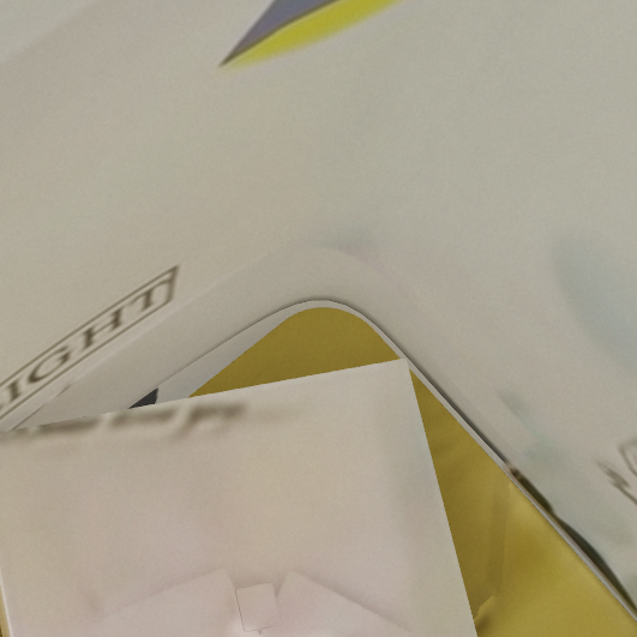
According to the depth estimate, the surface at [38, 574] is sixty-two centimetres from the camera.
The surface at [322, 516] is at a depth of sixty-four centimetres.
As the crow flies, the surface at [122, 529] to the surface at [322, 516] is seven centimetres.
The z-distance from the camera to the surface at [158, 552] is sixty-three centimetres.
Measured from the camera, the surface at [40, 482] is sixty-three centimetres away.
